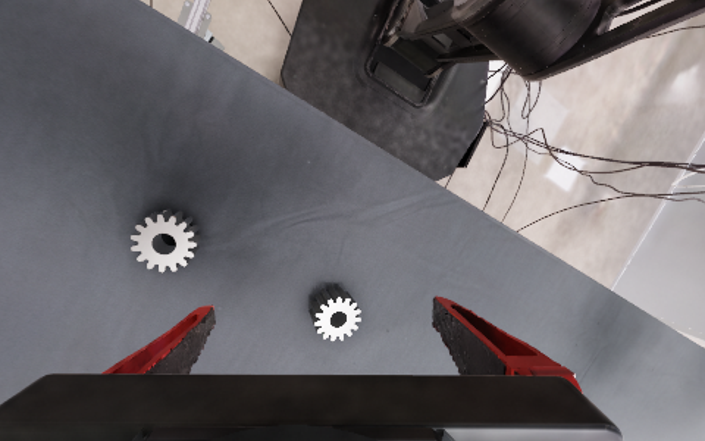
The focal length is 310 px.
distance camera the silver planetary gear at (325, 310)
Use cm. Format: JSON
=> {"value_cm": 25.3}
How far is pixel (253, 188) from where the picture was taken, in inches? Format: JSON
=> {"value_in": 9.6}
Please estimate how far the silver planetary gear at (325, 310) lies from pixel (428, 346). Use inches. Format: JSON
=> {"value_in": 5.5}
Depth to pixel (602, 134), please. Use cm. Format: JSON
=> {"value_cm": 157.9}
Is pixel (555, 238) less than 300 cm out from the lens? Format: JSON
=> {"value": true}
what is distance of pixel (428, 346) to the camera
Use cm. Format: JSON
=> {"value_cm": 32.7}
